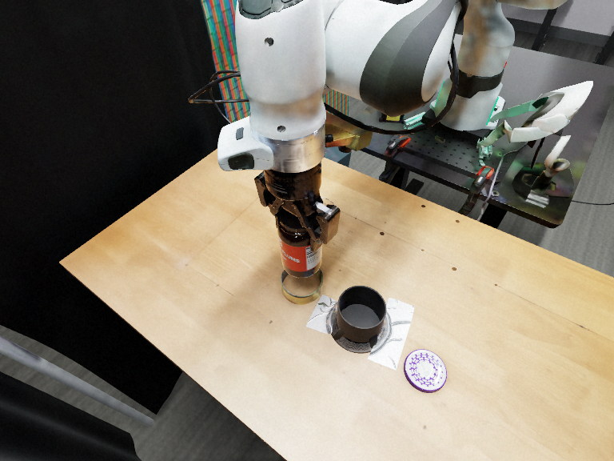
What depth does the camera see the dark cylindrical holder seen at (358, 321) at?
618 mm.

What's the camera's distance to the hollow ring seen at (289, 294)?
635 mm.

Is it more than 2000 mm from the camera to the point at (557, 103)?
No.

Of the two, the point at (113, 197) and the point at (289, 294), which is closest to the camera?
The point at (289, 294).

